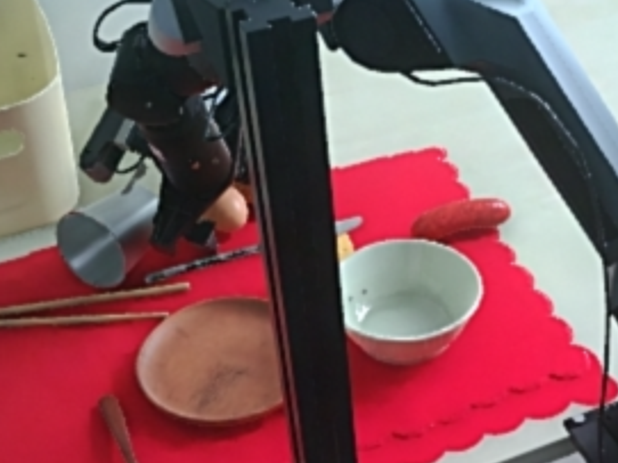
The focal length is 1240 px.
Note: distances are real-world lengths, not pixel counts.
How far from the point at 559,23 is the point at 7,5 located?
61.6 cm

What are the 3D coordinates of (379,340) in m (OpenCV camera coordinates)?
(0.056, 0.087, 0.981)

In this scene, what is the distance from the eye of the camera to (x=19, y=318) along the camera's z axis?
111.6cm

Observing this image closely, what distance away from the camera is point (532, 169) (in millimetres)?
1234

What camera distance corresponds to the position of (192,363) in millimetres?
1037

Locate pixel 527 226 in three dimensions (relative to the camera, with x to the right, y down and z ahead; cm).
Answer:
(20.6, -0.4, 116.2)

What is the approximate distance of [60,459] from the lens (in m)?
0.975

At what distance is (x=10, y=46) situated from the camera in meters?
1.356

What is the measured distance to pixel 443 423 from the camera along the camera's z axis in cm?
96.9

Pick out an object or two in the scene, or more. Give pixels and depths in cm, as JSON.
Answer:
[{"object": "cream bin", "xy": [1, 140], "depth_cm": 135.2}, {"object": "bowl", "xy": [443, 290], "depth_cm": 106.6}, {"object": "red sausage", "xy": [480, 215], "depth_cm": 113.9}, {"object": "silver metal cup", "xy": [103, 249], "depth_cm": 116.8}]

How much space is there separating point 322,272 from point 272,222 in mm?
42

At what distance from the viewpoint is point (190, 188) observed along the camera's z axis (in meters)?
1.082

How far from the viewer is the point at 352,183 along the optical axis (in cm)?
123.3

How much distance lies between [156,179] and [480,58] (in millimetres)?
573
